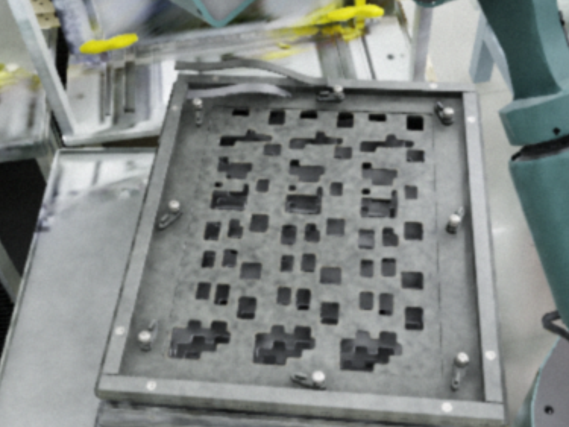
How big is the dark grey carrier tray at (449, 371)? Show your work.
Actual size ≈ 23.7 cm
Edges: (136, 226), (494, 253)
Size in the image = √((494 − 136)² + (253 − 226)²) = 359 px
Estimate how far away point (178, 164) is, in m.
0.571
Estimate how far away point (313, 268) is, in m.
0.534
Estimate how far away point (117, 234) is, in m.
0.693
